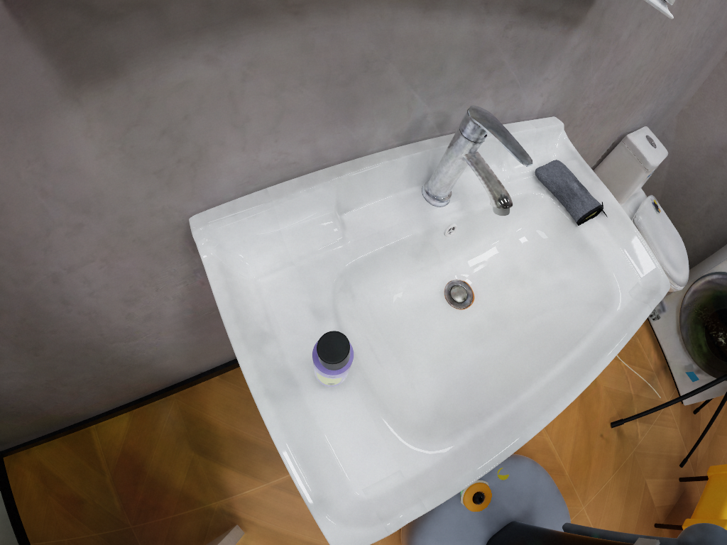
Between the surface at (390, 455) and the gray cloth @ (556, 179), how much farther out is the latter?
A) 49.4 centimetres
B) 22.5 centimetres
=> B
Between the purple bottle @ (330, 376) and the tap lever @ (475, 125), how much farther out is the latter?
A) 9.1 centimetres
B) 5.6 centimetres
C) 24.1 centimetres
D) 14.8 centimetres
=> B
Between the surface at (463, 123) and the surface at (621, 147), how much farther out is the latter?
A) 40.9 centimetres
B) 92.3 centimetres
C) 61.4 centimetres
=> C
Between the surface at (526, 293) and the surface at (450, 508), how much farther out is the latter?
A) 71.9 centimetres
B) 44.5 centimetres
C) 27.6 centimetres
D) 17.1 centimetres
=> D
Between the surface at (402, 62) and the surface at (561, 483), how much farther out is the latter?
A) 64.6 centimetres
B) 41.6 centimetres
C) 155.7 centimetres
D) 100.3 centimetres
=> A
